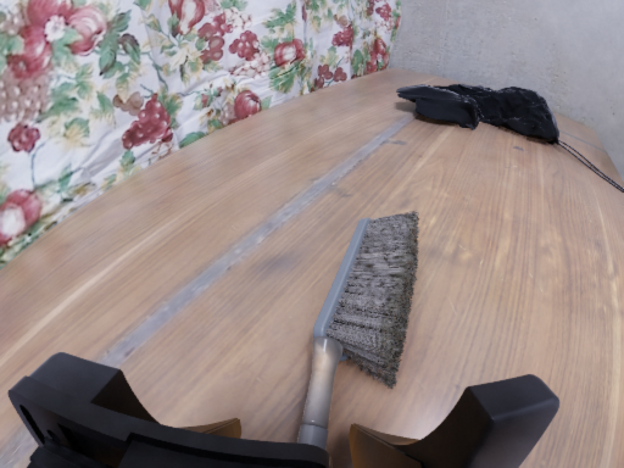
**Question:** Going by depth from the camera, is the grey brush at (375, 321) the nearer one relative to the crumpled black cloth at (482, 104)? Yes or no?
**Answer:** yes

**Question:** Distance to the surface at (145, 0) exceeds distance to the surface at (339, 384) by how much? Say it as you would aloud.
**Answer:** one hundred three millimetres

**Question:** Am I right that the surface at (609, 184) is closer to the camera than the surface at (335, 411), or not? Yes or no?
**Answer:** no

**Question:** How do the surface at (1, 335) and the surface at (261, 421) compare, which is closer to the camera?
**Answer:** the surface at (261, 421)

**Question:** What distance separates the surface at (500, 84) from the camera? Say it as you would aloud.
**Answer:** seven hundred forty-four millimetres

